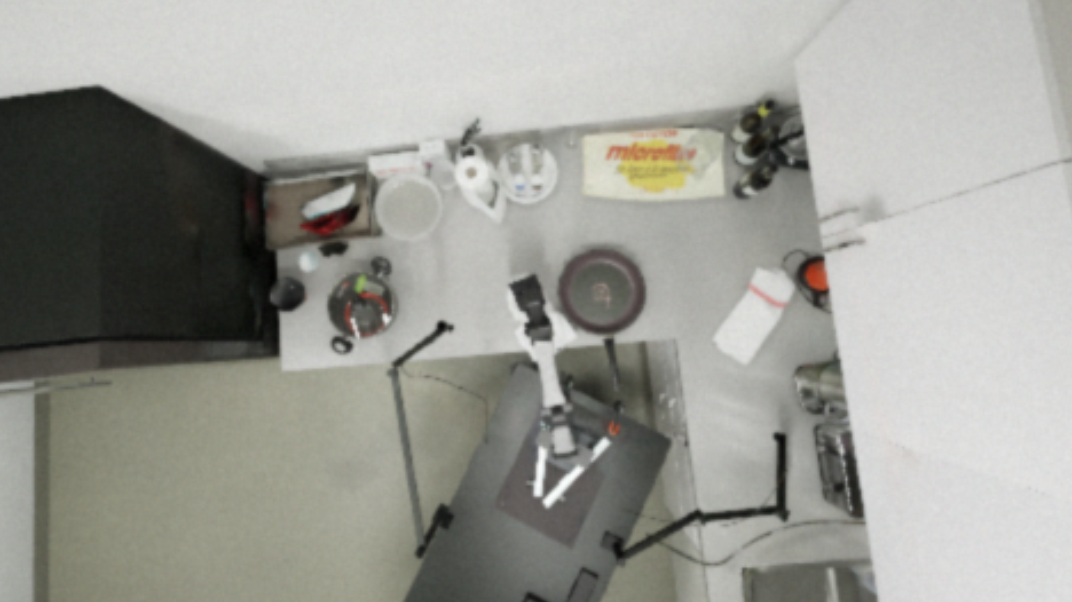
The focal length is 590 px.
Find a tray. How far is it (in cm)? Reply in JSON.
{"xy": [301, 191], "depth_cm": 228.6}
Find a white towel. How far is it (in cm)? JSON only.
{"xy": [741, 333], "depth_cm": 212.0}
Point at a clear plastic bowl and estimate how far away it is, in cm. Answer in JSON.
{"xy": [413, 211], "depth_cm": 227.4}
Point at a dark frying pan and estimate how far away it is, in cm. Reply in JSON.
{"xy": [615, 298], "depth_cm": 217.9}
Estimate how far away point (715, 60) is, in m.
1.73
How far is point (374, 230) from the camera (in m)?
2.29
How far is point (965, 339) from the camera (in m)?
1.14
